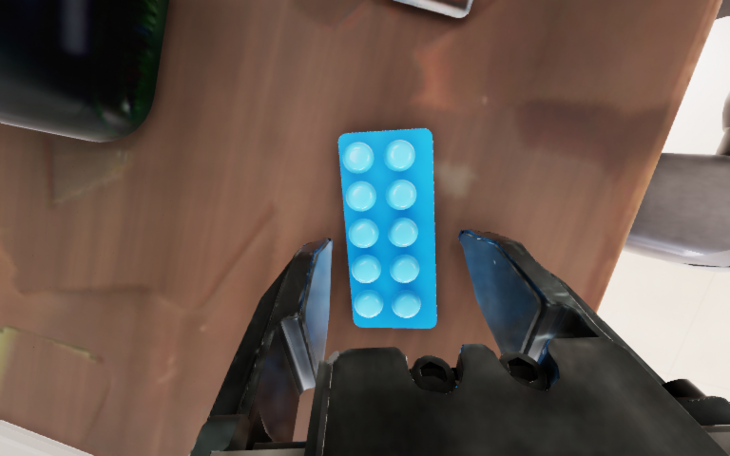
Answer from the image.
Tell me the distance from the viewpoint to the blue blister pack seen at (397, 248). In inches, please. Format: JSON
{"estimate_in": 4.7}
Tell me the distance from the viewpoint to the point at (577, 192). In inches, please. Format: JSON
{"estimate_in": 4.6}
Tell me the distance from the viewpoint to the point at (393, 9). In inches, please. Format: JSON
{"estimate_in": 4.3}
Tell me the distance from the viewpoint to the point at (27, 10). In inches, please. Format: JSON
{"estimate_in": 2.7}
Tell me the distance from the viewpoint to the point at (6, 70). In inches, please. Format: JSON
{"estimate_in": 2.7}
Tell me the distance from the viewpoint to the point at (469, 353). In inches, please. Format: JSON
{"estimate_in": 1.2}
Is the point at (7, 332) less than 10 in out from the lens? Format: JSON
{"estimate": true}
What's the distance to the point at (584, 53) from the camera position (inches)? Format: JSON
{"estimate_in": 4.3}
